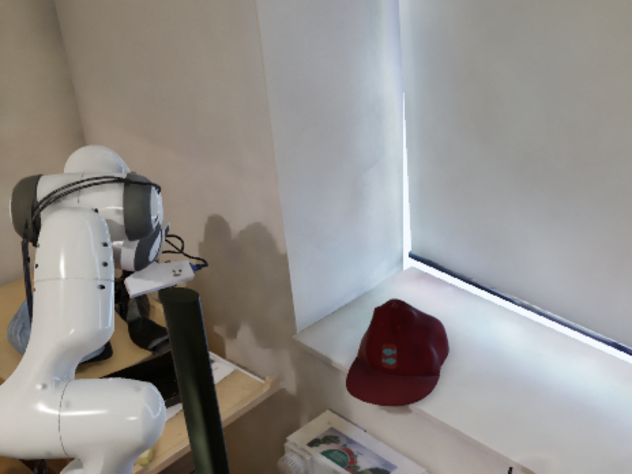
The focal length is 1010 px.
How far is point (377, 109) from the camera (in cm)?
222.6
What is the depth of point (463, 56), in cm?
208.0
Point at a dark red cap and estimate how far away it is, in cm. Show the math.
Pixel: (386, 369)
Opposite edges: (361, 342), (439, 374)
Span in pixels = √((439 - 361)² + (374 - 342)²) = 84 px
Actual span ≈ 18.0 cm
Distance from the camera = focal length · actual span / span in pixels = 1010 · 18.0 / 84 = 216.4 cm
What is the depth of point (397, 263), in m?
2.444
